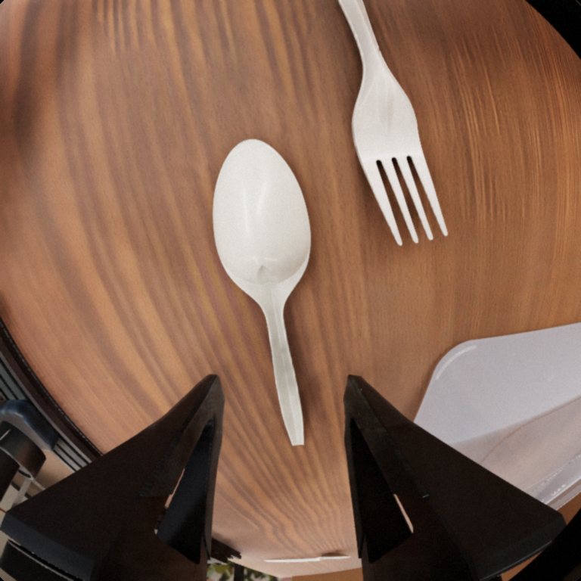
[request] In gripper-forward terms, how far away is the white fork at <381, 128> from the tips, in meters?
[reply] Roughly 0.033 meters
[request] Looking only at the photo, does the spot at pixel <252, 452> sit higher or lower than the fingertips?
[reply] Lower
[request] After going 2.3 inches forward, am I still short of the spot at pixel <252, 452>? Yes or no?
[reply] No
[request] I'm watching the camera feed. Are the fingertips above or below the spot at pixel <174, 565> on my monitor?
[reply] Above
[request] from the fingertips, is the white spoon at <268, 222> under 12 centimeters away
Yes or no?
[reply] Yes
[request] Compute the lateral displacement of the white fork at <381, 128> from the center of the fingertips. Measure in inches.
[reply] Right by 1.4 inches
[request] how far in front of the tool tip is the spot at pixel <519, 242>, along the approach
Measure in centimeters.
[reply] Roughly 3.7 centimeters
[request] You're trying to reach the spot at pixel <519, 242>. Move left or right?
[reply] Right
